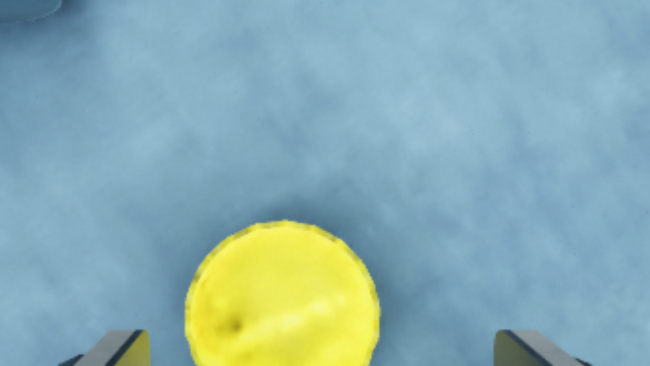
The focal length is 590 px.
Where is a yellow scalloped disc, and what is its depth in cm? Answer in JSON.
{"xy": [309, 288], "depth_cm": 16.4}
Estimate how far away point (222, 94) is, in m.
0.164
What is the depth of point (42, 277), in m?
0.166
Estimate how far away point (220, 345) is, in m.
0.157
